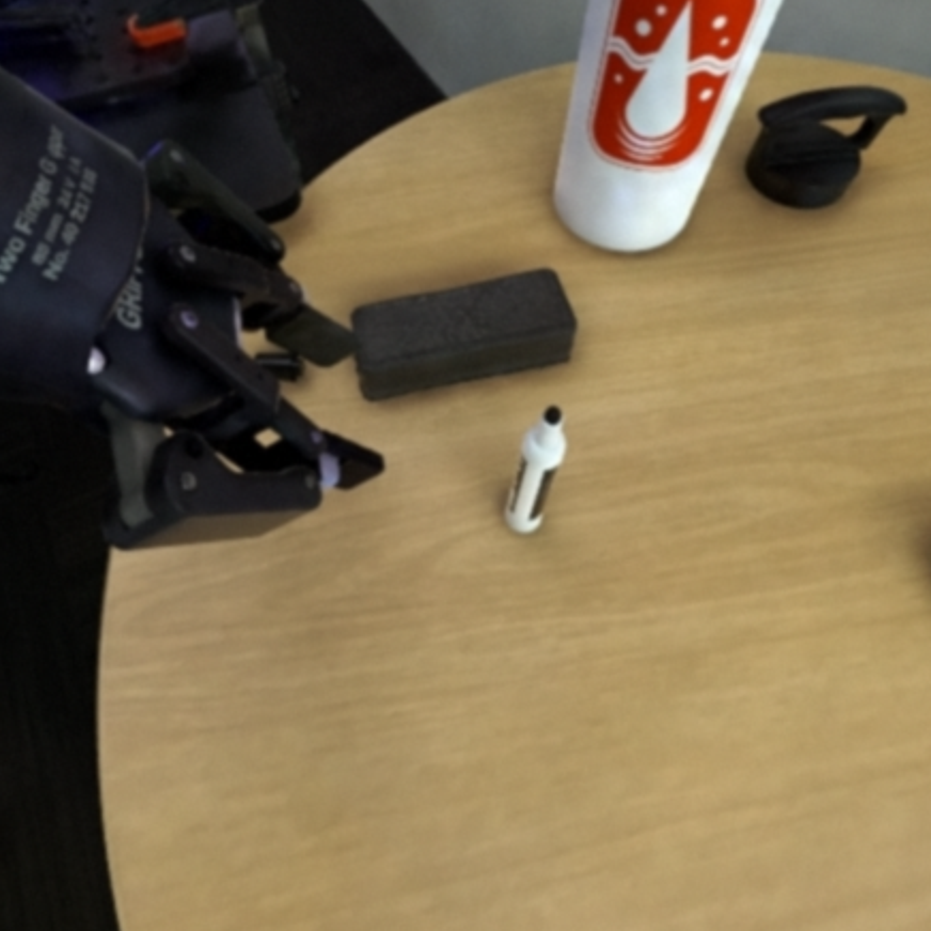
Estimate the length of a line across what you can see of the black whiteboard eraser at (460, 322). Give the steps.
Physical size ≈ 5.4 cm
Edges: (454, 288), (472, 379)
Size in the image = √((472 − 454)² + (379 − 288)²) = 93 px
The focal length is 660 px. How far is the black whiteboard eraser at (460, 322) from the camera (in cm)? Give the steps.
Depth = focal length × physical size / size in the image = 660 × 5.4 / 93 = 38.3 cm
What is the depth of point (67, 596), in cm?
98.5
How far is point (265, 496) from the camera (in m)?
0.184
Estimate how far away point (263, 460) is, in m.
0.218
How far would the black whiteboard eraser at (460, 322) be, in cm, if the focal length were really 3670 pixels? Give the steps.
Depth = focal length × physical size / size in the image = 3670 × 5.4 / 93 = 213.1 cm
